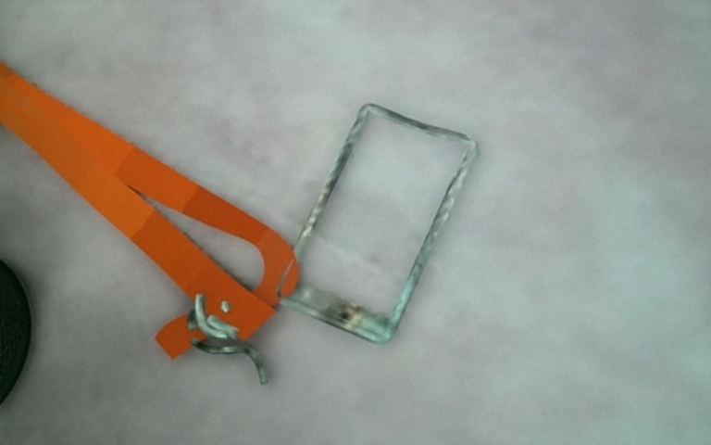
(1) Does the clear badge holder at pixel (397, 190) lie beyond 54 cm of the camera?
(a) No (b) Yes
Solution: (a) No
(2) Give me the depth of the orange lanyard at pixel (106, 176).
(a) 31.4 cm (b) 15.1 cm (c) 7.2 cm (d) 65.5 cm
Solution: (a) 31.4 cm
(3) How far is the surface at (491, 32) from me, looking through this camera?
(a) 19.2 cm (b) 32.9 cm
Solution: (b) 32.9 cm
